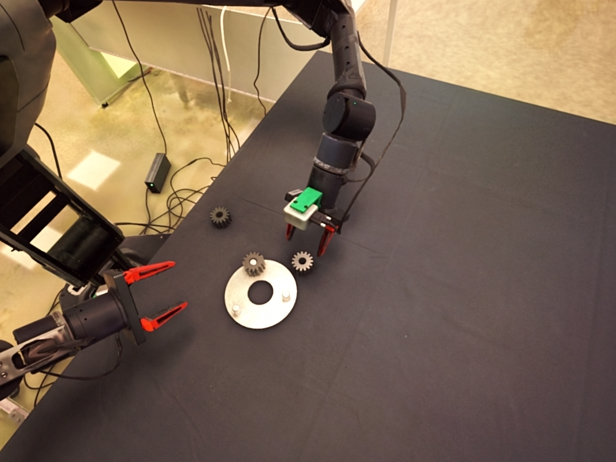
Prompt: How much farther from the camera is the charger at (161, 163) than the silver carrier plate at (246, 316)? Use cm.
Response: 132

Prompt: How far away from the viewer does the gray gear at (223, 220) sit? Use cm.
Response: 75

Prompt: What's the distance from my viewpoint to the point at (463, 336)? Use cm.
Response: 62

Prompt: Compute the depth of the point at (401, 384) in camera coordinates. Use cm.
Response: 59

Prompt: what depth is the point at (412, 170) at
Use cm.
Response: 82

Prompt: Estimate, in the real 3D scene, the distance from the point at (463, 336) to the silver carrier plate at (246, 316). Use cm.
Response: 39

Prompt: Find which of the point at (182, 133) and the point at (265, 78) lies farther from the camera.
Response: point at (182, 133)

